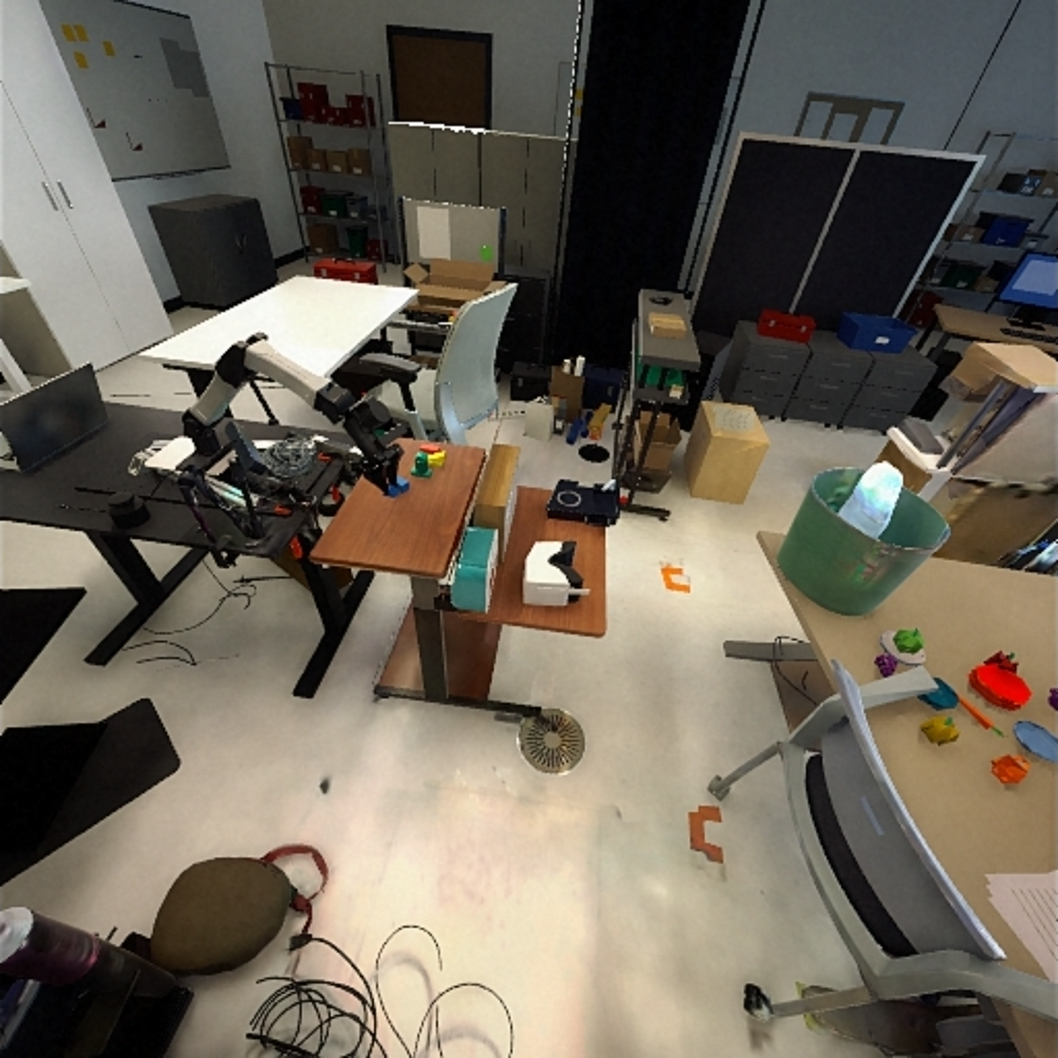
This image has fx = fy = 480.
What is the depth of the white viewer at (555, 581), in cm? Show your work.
Physical size ≈ 18.1 cm
Edges: (555, 541), (555, 605)
Size in the image = 605 - 541 = 64 px
Depth = focal length * physical size / size in the image = 480 * 18.1 / 64 = 135.8 cm
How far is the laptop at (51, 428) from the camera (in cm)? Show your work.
Physical size ≈ 21.0 cm
Edges: (32, 388), (62, 450)
Size in the image = sqrt((62 - 32)^2 + (450 - 388)^2) = 69 px
Depth = focal length * physical size / size in the image = 480 * 21.0 / 69 = 146.1 cm
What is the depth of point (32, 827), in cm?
132.2
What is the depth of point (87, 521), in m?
1.240
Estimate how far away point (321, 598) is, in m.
1.717
